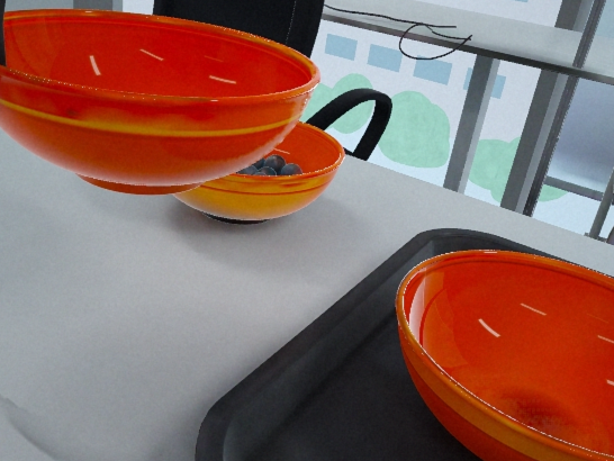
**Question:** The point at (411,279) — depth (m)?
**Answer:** 0.310 metres

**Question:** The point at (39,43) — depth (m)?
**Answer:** 0.305 metres

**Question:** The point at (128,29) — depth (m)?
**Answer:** 0.334 metres

